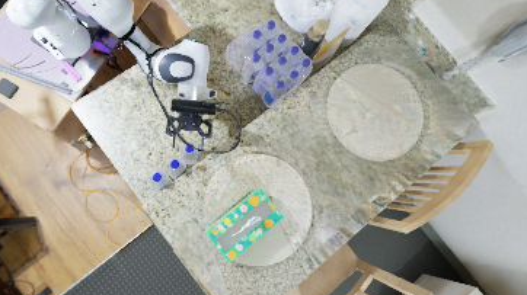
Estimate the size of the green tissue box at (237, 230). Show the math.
Real size: about 22.4 cm
Opposite edges: (217, 247), (272, 202)
Size in pixels = sqrt((272 - 217)^2 + (247 - 202)^2) = 71 px
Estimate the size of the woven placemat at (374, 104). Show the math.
Real size: about 37.2 cm
Opposite edges: (374, 64), (374, 160)
Size in pixels = 160 - 64 = 96 px
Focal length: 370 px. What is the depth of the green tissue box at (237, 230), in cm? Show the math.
Distance from the camera = focal length * real size / size in pixels = 370 * 22.4 / 71 = 116.7 cm
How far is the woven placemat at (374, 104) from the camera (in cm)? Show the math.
Distance from the camera = focal length * real size / size in pixels = 370 * 37.2 / 96 = 143.4 cm
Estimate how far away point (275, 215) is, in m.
1.19
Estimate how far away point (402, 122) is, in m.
1.39
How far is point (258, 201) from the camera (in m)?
1.20
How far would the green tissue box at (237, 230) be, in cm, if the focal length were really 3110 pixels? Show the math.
Distance from the camera = focal length * real size / size in pixels = 3110 * 22.4 / 71 = 981.2 cm
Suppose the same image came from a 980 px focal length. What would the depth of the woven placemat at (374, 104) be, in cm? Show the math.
Distance from the camera = focal length * real size / size in pixels = 980 * 37.2 / 96 = 379.8 cm
